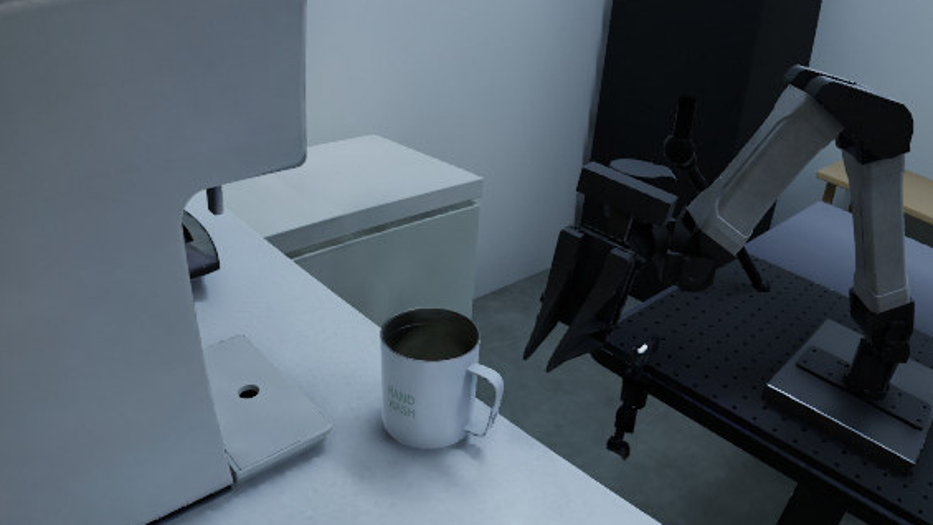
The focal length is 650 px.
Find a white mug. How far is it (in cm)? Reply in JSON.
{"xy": [441, 402], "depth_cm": 51.8}
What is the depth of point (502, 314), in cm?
240.2
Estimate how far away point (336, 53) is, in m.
1.598
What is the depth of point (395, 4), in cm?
166.1
